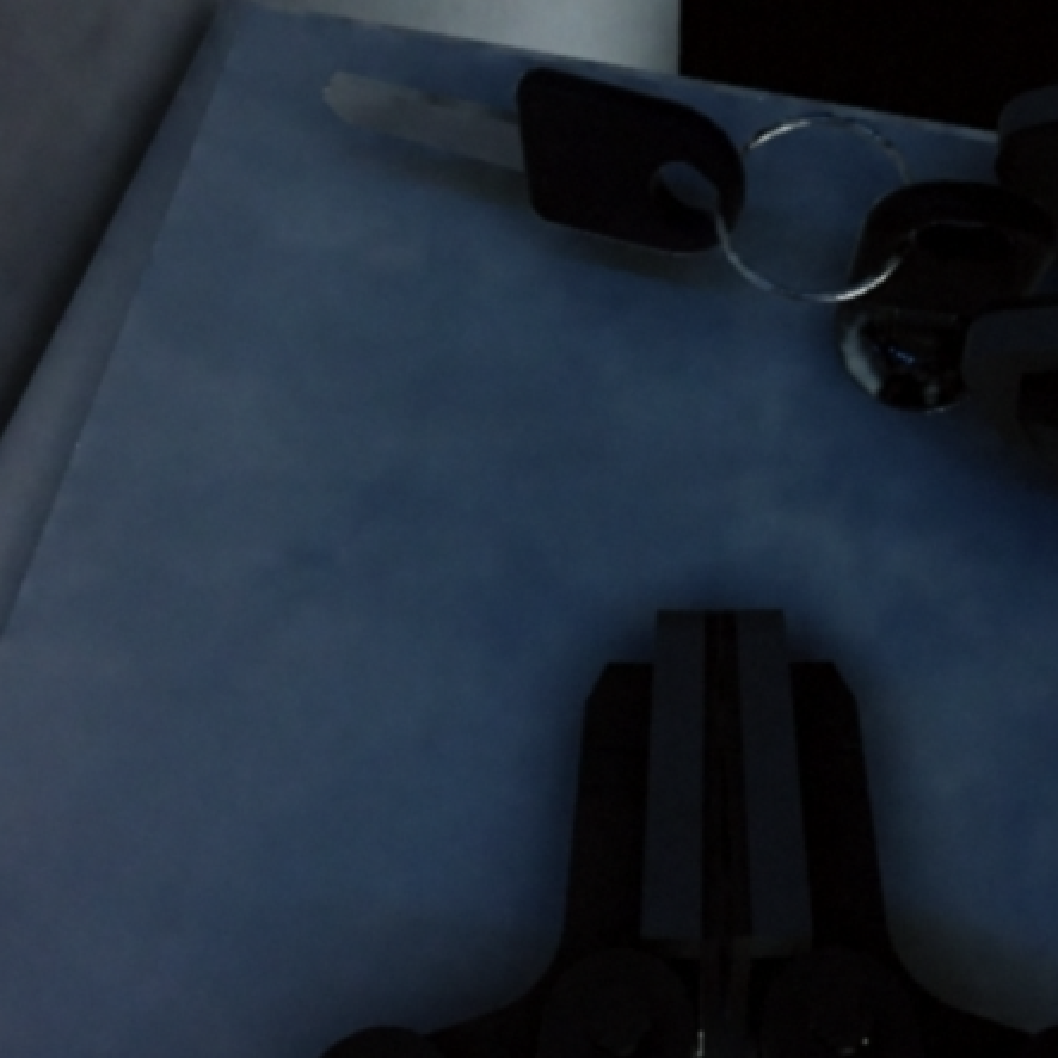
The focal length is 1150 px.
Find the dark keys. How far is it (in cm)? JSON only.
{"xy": [932, 278], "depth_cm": 12.9}
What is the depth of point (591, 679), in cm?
13.9
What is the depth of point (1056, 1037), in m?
0.089
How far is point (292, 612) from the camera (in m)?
0.142
